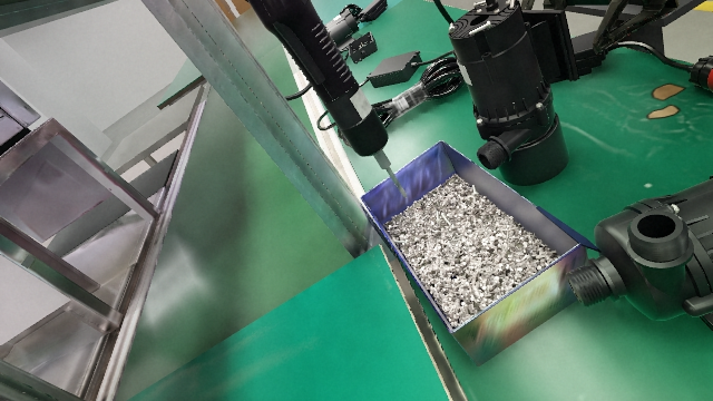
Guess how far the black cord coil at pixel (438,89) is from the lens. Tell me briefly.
About 26.7 in from the camera.
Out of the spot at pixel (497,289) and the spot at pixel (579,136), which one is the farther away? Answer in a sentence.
The spot at pixel (579,136) is the farther one.
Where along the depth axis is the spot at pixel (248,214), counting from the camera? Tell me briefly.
About 29.8 in.
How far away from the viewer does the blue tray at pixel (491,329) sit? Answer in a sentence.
The camera is 12.2 in from the blue tray at pixel (491,329).
